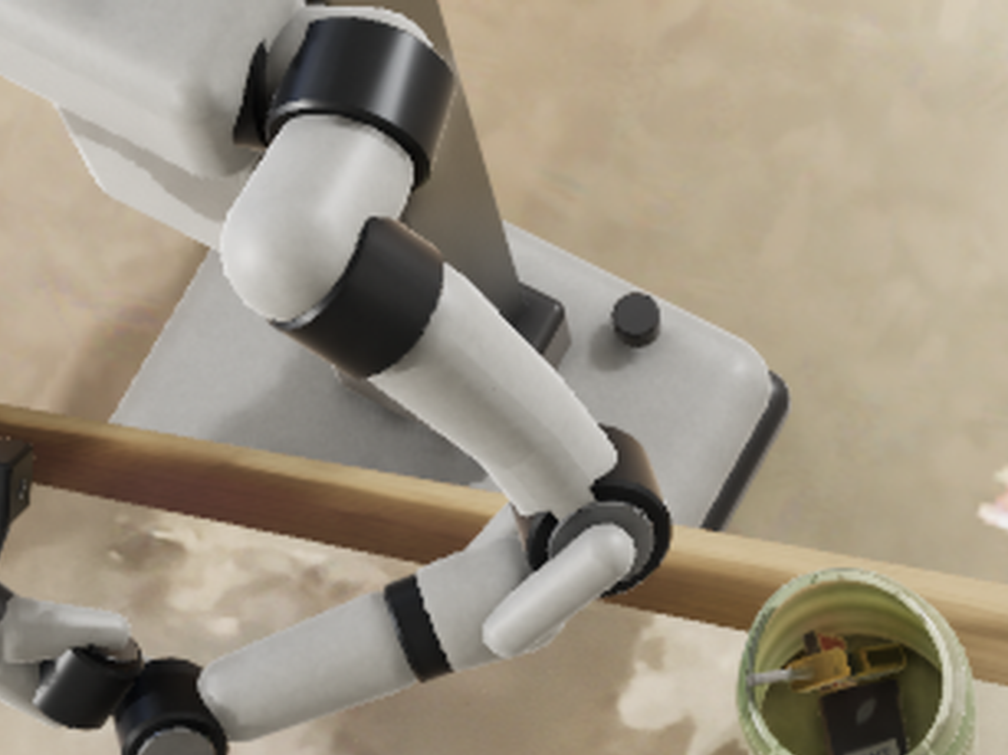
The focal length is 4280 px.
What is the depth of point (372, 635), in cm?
253.3
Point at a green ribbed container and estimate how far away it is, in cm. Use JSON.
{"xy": [812, 605], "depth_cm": 278.5}
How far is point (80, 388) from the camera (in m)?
3.748
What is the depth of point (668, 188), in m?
3.780
